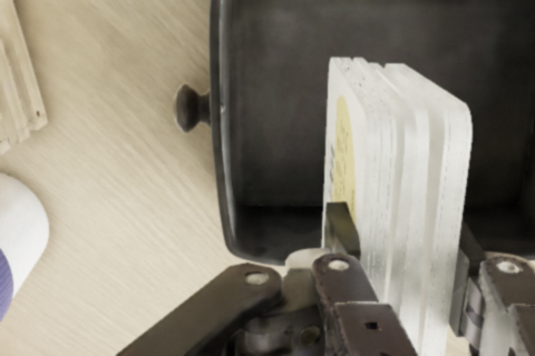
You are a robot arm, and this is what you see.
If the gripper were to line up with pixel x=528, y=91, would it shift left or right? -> Right.
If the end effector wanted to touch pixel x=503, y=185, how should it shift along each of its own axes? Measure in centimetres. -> Right by 9.1 centimetres, then down by 3.8 centimetres, then forward by 13.8 centimetres.
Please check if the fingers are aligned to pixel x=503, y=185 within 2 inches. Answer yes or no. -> No.
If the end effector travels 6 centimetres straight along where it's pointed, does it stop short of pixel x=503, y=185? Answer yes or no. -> Yes.
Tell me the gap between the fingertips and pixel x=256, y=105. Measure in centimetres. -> 14.6 centimetres.
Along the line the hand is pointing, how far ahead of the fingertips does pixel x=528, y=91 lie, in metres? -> 0.140 metres.
